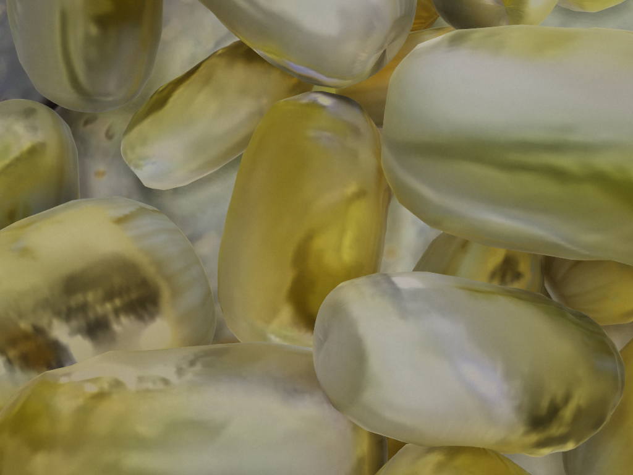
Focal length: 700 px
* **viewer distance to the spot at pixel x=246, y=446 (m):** 0.226
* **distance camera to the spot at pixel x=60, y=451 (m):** 0.216
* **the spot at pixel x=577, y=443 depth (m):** 0.239
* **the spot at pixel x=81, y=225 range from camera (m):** 0.287
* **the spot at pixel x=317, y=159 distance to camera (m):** 0.292
